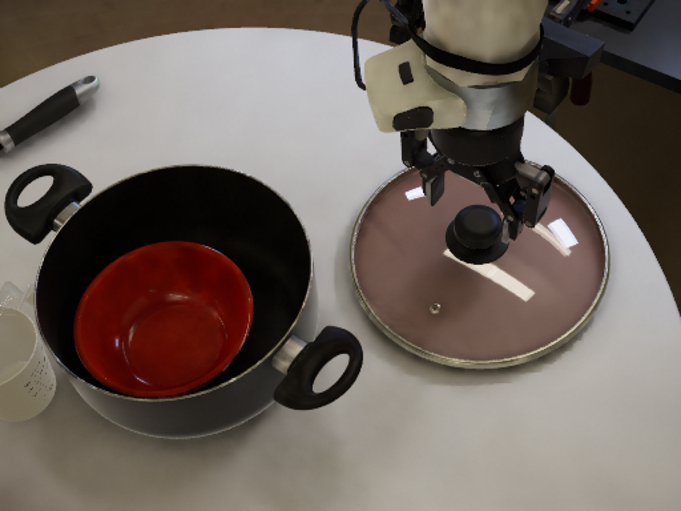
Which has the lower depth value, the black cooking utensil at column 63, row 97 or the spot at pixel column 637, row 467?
The spot at pixel column 637, row 467
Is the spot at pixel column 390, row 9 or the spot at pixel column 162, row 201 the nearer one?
The spot at pixel column 390, row 9
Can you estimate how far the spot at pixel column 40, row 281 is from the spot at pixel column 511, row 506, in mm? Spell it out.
Four hundred fifty millimetres
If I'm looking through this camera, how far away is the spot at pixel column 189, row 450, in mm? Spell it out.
Nine hundred thirty millimetres
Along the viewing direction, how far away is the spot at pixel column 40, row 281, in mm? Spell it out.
Nine hundred twenty-three millimetres
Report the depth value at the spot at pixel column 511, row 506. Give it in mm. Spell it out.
Eight hundred seventy-eight millimetres
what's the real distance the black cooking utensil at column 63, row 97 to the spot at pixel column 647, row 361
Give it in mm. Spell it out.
Six hundred seventy-one millimetres
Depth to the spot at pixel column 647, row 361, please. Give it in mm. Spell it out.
Nine hundred forty-three millimetres
